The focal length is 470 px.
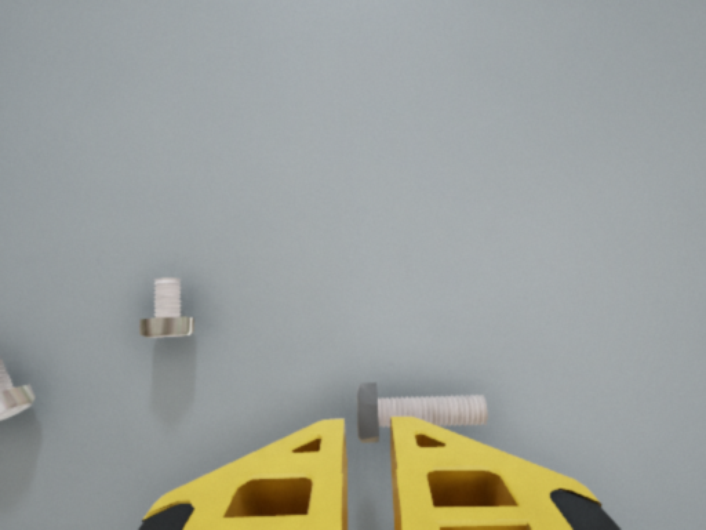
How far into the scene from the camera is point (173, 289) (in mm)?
107

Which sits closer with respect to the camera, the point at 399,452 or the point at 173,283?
the point at 399,452

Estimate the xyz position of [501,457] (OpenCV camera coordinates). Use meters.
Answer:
(0.023, 0.029, 0.072)

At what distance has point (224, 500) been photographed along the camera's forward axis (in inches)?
2.48

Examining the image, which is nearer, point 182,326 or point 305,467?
point 305,467

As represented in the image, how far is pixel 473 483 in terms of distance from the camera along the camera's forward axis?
0.070 meters

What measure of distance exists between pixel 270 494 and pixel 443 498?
0.026 metres

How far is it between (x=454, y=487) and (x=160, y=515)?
0.041m

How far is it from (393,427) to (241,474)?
2.8cm

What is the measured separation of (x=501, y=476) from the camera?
0.218ft

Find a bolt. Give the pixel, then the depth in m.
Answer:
(448, 416), 0.091 m

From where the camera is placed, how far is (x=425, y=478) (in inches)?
2.61

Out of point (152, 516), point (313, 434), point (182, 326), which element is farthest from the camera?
point (182, 326)

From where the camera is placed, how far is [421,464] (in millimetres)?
70

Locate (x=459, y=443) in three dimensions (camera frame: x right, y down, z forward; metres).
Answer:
(0.017, 0.029, 0.076)

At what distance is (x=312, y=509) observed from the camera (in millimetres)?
60

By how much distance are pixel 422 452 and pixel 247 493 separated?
2.7 centimetres

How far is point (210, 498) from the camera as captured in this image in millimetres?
63
